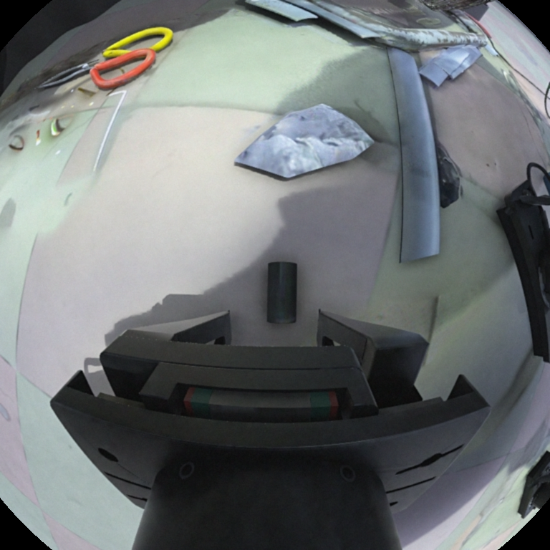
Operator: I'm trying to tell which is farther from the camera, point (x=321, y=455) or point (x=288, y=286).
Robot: Point (x=288, y=286).
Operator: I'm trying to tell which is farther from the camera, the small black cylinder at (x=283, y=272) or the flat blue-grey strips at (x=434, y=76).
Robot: The flat blue-grey strips.
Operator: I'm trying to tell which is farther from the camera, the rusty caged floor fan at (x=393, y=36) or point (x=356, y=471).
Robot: The rusty caged floor fan at (x=393, y=36).
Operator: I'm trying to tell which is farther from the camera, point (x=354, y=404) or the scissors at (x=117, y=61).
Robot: The scissors at (x=117, y=61).
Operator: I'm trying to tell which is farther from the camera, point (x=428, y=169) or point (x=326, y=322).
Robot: Point (x=428, y=169).
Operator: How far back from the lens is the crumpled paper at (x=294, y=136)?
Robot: 0.151m.
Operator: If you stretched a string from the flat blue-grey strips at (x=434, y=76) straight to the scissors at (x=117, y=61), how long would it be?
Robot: 0.369m.
